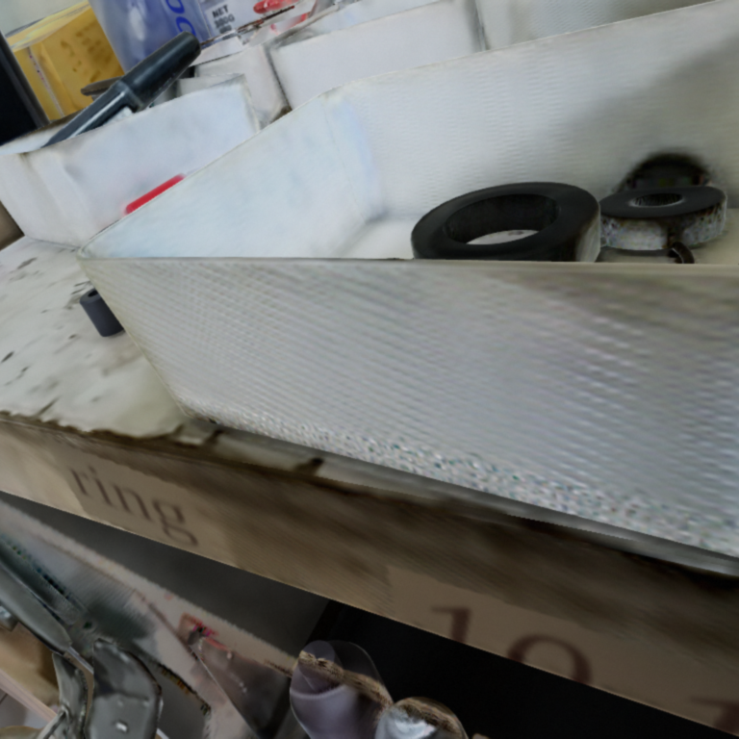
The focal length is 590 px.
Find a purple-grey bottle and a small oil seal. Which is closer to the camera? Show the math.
Purple-grey bottle: at (335, 681), depth ≈ 33.1 cm
Small oil seal: at (661, 222), depth ≈ 11.2 cm
Depths: 11.2 < 33.1
Answer: small oil seal
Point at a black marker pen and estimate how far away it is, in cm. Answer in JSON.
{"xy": [156, 79], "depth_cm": 29.7}
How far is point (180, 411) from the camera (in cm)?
13.0
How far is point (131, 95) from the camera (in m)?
0.29
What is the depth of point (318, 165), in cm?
15.4
